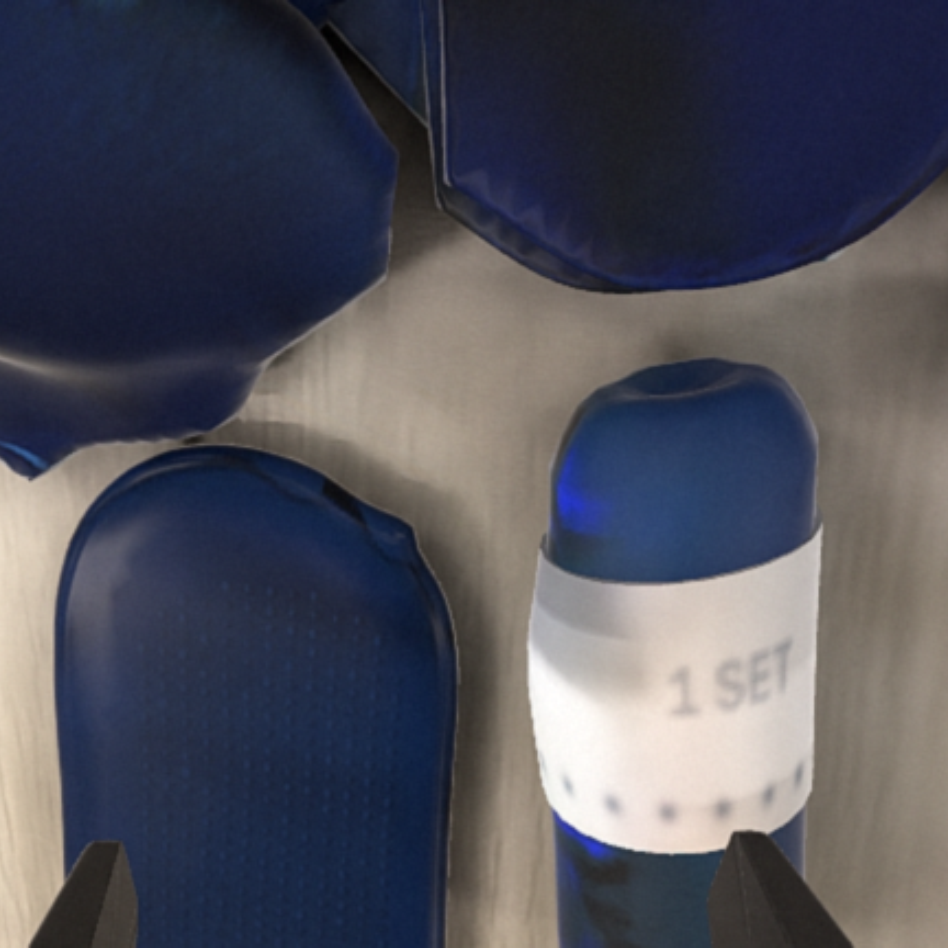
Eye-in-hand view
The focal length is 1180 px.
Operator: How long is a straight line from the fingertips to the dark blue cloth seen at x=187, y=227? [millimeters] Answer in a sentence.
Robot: The distance separating the dark blue cloth seen at x=187, y=227 from the fingertips is 101mm.
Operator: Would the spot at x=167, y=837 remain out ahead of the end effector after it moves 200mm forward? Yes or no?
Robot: No.
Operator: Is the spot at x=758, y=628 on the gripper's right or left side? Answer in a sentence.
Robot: Relative to my fingers, the spot at x=758, y=628 is on my right.
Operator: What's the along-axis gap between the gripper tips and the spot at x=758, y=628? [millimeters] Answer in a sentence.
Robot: The remaining forward travel before the fingers are even with the spot at x=758, y=628 is 57mm.
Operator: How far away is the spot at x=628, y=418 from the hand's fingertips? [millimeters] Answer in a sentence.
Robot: From the end effector fingertips to the spot at x=628, y=418 it is 88mm.
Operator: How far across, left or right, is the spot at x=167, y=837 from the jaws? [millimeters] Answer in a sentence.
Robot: The side offset from the fingertips to the spot at x=167, y=837 works out to 47mm left.
